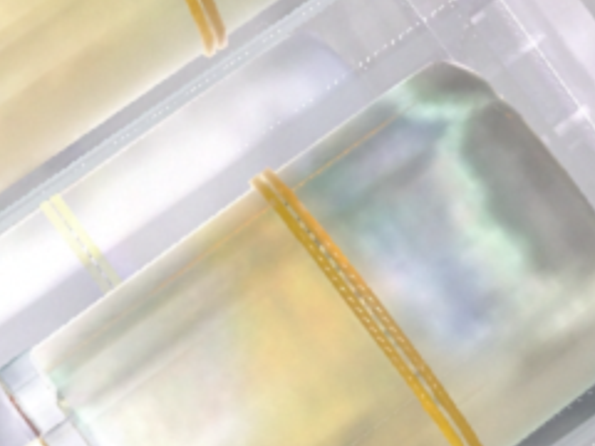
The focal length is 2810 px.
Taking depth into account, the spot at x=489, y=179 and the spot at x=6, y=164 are 5.2 centimetres apart.
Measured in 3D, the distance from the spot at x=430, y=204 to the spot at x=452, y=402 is 2.0 centimetres.
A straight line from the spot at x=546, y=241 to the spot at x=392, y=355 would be 2.0 centimetres long.
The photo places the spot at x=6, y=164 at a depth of 29.8 centimetres.
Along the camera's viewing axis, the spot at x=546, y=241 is 28.4 centimetres out.
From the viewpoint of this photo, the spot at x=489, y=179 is 28.4 centimetres away.
